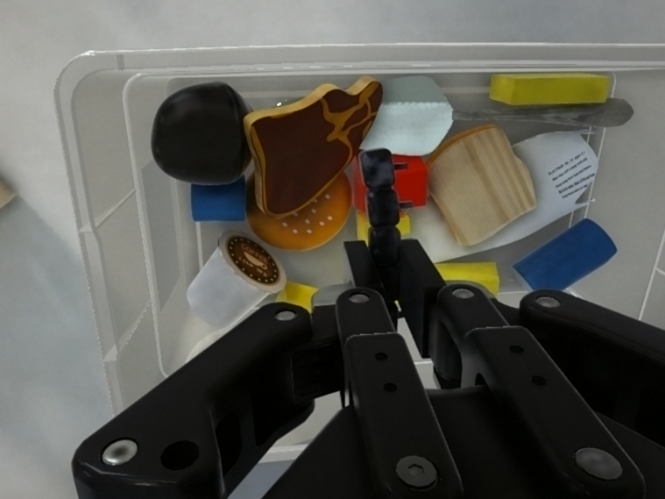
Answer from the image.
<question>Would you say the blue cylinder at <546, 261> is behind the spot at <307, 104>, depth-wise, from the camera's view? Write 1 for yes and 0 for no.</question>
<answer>1</answer>
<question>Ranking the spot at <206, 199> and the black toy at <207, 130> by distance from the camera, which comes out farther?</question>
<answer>The spot at <206, 199></answer>
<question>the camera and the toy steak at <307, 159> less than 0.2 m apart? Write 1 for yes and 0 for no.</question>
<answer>0</answer>
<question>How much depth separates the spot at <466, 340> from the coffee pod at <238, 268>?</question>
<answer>0.183 m</answer>
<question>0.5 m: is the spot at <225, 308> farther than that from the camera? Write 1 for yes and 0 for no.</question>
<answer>0</answer>
